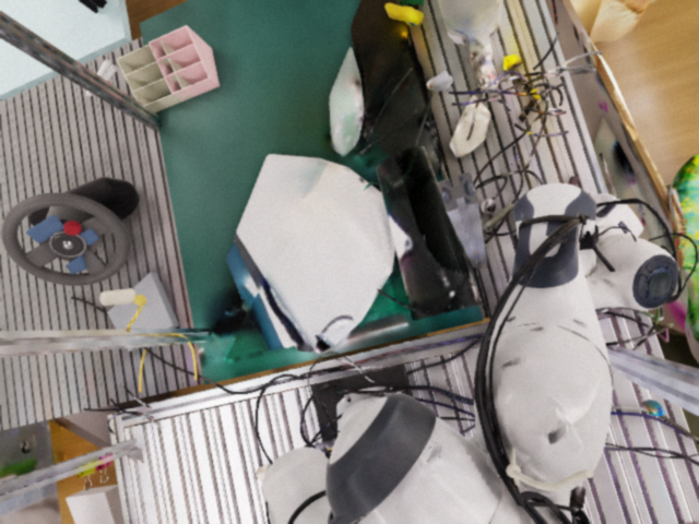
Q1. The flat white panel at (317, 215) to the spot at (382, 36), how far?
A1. Around 42.6 cm, point to point.

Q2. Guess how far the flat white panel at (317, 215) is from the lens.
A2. It's about 108.2 cm away.

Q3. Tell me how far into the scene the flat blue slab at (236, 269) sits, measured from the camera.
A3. It's roughly 114.3 cm from the lens.

